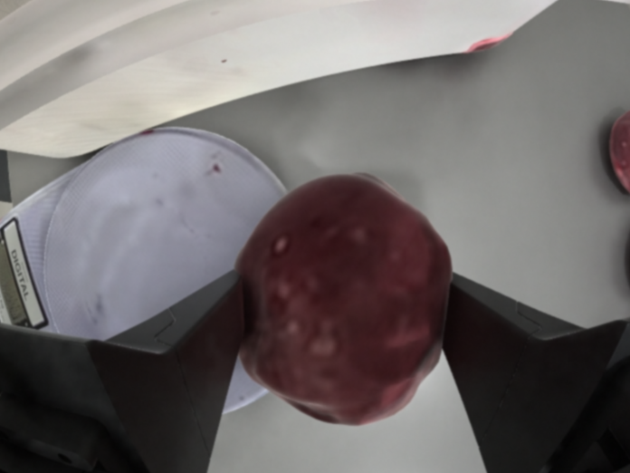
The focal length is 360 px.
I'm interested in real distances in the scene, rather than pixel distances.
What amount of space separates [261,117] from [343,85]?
0.169 feet

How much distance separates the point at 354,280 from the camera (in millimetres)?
83

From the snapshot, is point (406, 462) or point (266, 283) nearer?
point (266, 283)

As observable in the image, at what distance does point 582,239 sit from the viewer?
0.200 meters

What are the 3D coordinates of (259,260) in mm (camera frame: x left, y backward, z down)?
(15, -93, 6)

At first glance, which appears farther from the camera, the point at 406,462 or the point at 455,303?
the point at 406,462

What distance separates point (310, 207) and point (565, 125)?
0.223 metres

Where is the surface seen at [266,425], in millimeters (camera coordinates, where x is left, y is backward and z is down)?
(28, -188, 111)

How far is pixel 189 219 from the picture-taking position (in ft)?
0.490

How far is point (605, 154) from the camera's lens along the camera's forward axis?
20.3 centimetres

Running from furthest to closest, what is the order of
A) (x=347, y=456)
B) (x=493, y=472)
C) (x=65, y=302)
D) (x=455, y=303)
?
1. (x=347, y=456)
2. (x=65, y=302)
3. (x=455, y=303)
4. (x=493, y=472)

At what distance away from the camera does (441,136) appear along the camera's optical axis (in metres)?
0.196

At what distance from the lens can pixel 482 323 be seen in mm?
77

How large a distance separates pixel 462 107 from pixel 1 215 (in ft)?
5.085

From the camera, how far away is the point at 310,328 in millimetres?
81

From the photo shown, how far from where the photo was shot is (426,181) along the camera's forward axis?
0.639 feet

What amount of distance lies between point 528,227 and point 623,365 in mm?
182
